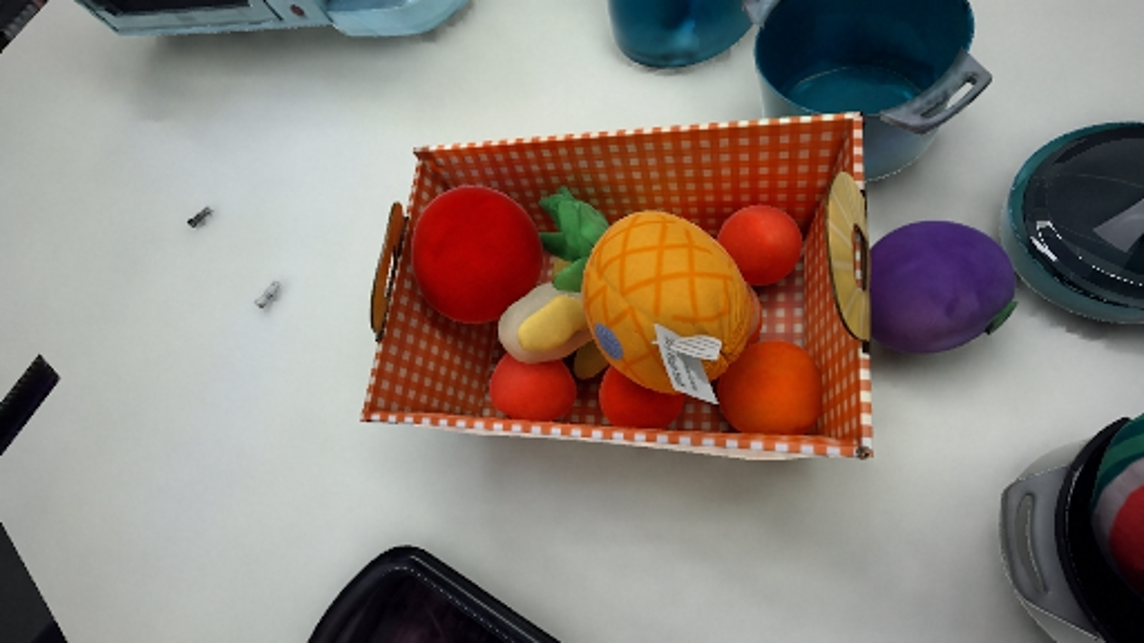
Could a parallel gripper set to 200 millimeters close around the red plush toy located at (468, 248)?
Yes
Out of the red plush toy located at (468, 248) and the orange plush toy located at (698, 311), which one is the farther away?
red plush toy
